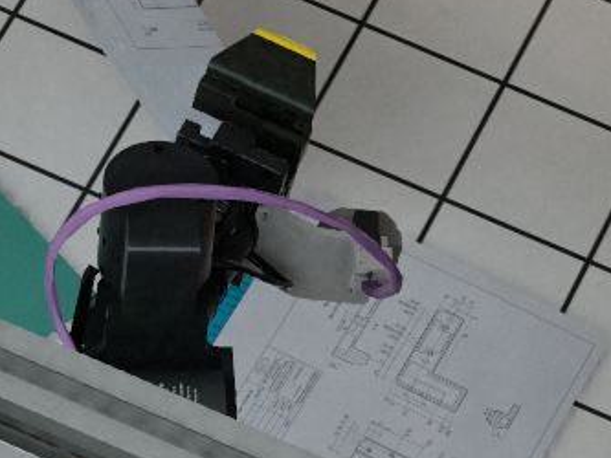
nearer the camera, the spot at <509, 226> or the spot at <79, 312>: the spot at <79, 312>
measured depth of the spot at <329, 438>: 2.67m
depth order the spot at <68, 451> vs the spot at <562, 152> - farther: the spot at <562, 152>
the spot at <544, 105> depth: 2.82m
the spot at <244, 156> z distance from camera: 2.24m
